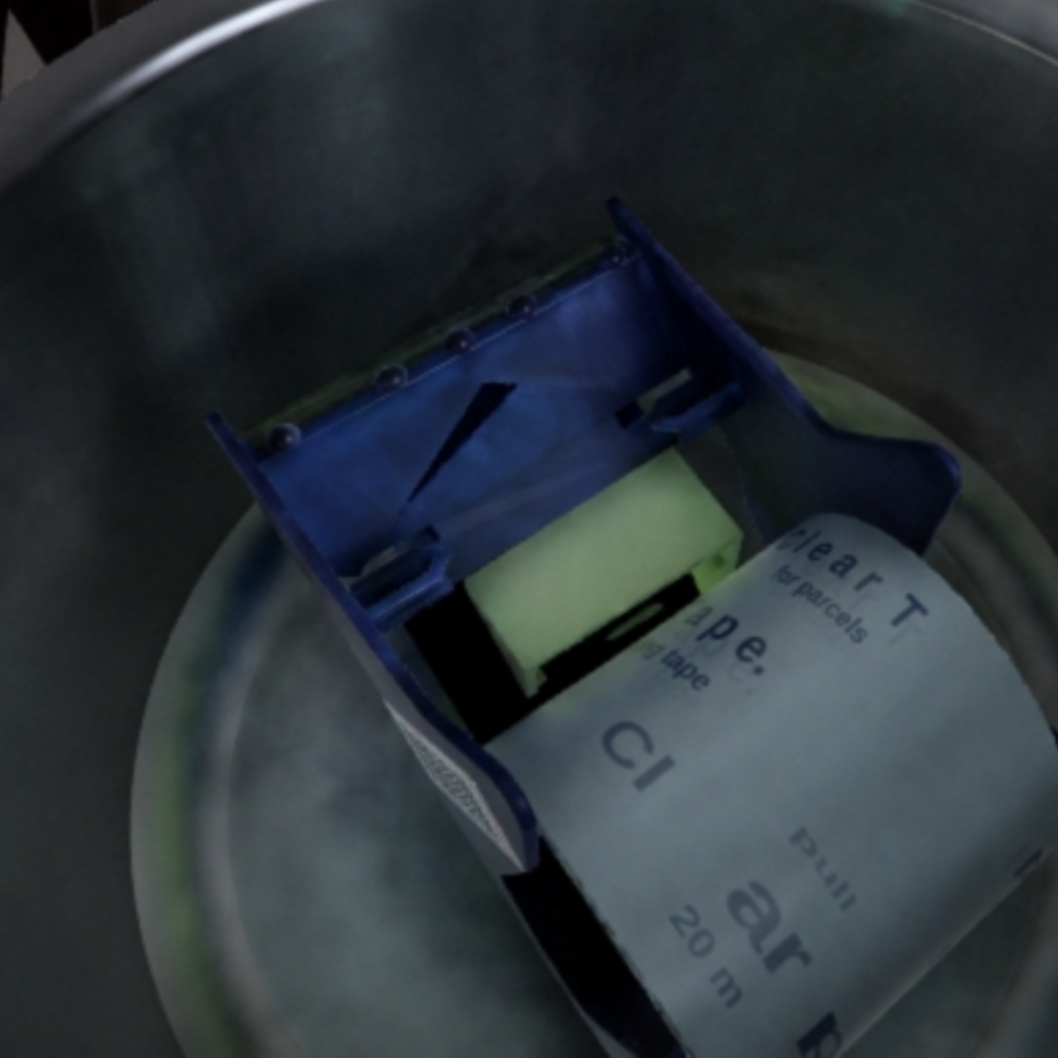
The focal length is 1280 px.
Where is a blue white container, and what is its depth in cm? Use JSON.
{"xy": [701, 859], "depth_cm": 12.1}
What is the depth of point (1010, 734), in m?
0.133
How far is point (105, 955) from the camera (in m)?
0.138
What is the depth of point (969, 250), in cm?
17.0
